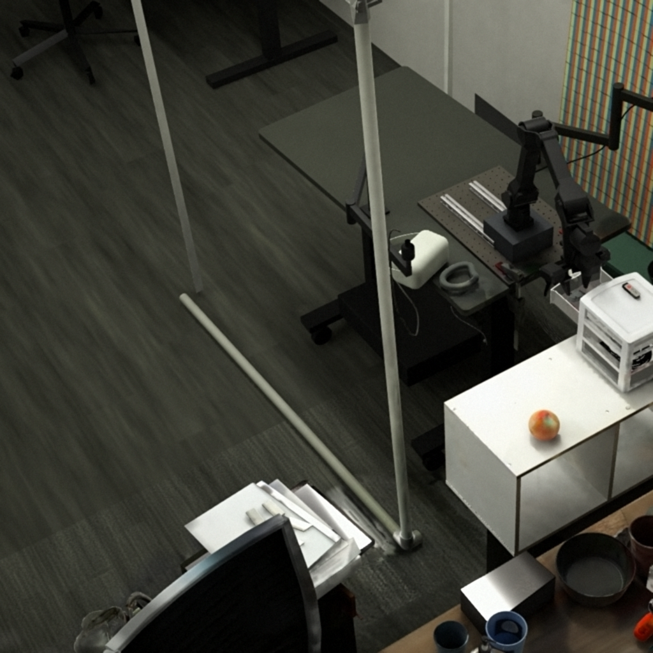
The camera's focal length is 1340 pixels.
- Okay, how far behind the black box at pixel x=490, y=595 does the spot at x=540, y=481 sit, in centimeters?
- 60 cm
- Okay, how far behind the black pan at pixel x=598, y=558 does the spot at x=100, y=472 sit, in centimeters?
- 133 cm
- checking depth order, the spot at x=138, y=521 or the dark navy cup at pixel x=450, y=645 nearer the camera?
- The dark navy cup at pixel x=450, y=645
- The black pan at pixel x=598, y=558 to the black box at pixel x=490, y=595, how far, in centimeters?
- 30 cm
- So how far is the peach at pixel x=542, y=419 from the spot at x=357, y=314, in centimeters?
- 146 cm
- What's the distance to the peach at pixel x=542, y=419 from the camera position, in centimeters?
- 316 cm
